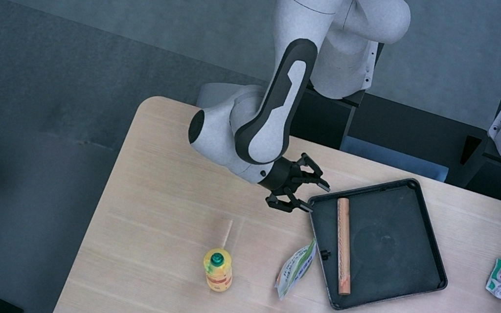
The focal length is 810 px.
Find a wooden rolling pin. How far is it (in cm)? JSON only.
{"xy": [341, 207], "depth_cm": 194.0}
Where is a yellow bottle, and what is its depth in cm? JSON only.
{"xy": [214, 274], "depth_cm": 171.8}
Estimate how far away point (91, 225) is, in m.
1.950
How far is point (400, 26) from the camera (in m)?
1.716
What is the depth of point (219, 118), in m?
1.554
